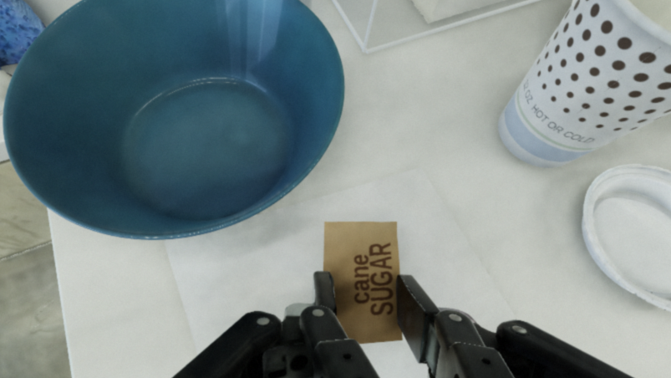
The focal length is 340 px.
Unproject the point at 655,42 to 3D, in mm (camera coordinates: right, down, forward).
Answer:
(129, -59, 155)

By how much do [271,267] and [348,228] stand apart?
60 mm

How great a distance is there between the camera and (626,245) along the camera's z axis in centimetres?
23.3

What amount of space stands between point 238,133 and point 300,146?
0.177 ft

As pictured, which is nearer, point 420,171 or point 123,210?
point 123,210

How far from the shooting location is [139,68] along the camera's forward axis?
0.752 feet

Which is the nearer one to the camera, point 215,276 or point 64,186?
point 64,186

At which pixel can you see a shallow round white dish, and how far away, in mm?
[665,249], 235 mm

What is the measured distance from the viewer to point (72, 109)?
7.65 inches

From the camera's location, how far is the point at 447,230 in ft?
0.75

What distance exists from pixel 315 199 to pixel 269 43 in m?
0.11

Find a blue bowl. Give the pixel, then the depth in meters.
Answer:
[135,93], 0.233 meters

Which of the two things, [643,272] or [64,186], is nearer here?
[64,186]

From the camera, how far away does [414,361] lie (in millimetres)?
192

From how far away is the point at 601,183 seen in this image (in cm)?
23.9

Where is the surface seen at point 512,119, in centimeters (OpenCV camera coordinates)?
(11.7, -4.7, 24.6)

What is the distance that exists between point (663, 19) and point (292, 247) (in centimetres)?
24.5

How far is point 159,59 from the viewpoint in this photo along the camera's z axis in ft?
0.77

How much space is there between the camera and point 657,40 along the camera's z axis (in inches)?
6.09
